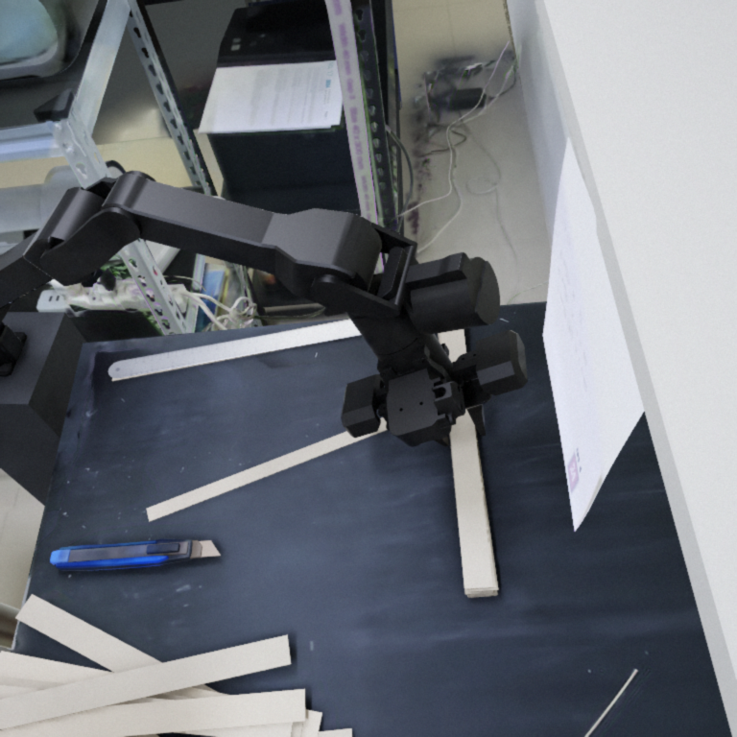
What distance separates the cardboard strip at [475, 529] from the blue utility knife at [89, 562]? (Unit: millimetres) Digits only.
386
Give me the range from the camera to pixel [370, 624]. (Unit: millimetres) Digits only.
705
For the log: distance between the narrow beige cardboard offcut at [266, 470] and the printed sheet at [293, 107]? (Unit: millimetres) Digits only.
1032
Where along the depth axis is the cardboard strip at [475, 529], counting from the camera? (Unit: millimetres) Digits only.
725
